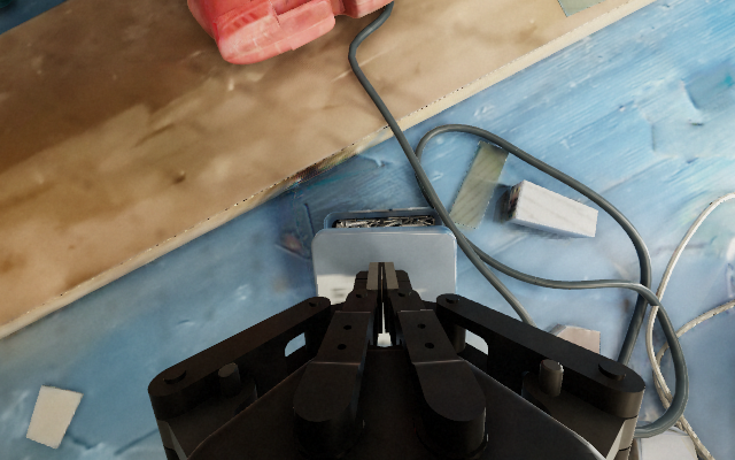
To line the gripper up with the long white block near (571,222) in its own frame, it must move 2.1 cm up.
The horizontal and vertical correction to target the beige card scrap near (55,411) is 27.1 cm left and 13.7 cm down.
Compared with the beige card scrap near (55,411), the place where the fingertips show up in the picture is higher.
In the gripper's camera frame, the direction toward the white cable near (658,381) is down.
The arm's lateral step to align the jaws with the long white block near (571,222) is 14.2 cm right.
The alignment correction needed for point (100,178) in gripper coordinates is 23.1 cm left and 5.2 cm up.
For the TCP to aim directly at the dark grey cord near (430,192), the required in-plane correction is 3.6 cm right and 4.4 cm up.
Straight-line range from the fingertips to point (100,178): 25.0 cm.
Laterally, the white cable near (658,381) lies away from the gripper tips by 20.2 cm right.
